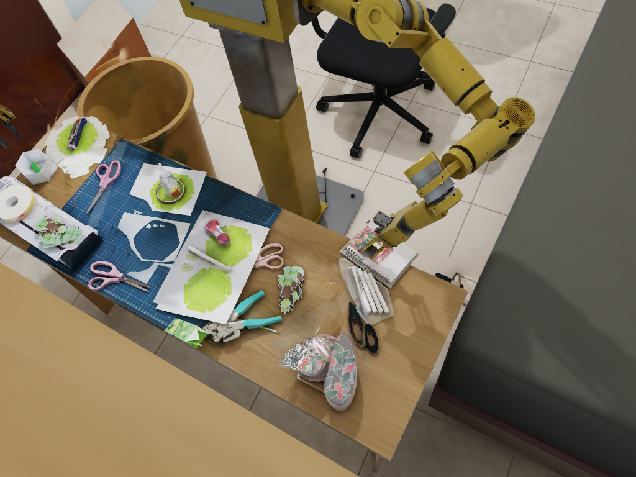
[request] Is the separation between the surface at (268, 376) and the camera under 2.8 m? Answer in JSON.
[reply] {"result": true}
[request] I'd like to know which is nearer the camera: the blue cutting mat seen at (233, 204) or the office chair seen at (394, 70). Answer in JSON.
[reply] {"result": "blue cutting mat"}
[request] checking depth order, the clear plastic bag seen at (358, 280) or the green hexagon paper sheet seen at (148, 171) nearer the camera? Answer in JSON.
[reply] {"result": "clear plastic bag"}
[request] distance from camera to the surface at (419, 461)? Answer in m. Answer in JSON.
[reply] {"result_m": 1.90}
